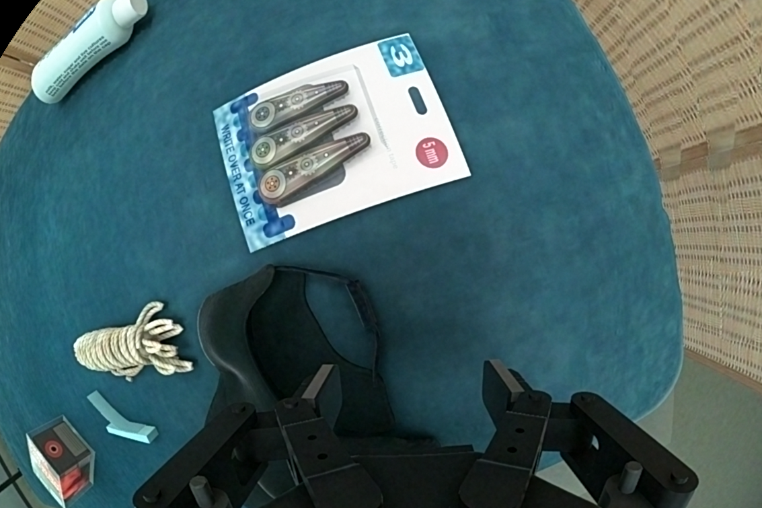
Input: If the gripper were to line up with the black cap seen at x=366, y=406, would it shift left or right?
Output: left
Input: From the fingertips, how far forward (along the gripper axis) is the surface at x=344, y=63 in millimetres? Spell it out.
Output: eighty-one millimetres
Input: If the end effector wanted to touch the surface at x=243, y=119, how should it shift along each of its own axes in millimetres? Spell it out.
Output: left one hundred twenty-seven millimetres / up one hundred sixty-four millimetres / forward eighty-two millimetres
Input: Quick check: fingertips to the surface at x=88, y=334, along the approach axis, how far in millimetres? Spell it out.
Output: sixty-four millimetres
